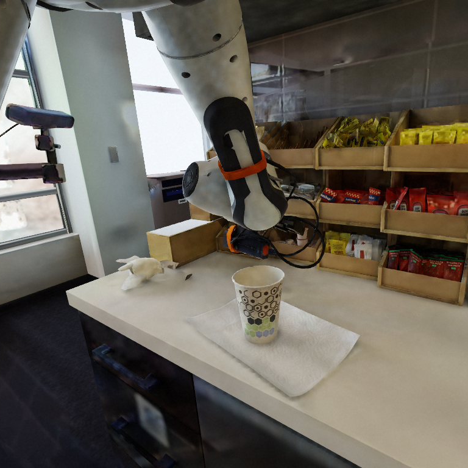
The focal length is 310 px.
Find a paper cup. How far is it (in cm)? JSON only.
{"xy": [262, 297], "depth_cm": 49.6}
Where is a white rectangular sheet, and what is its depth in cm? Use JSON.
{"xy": [308, 345], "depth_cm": 52.4}
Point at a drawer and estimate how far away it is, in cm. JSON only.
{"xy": [131, 415], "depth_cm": 78.1}
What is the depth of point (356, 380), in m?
0.446
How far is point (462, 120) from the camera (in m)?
0.662
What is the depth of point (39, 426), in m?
1.431
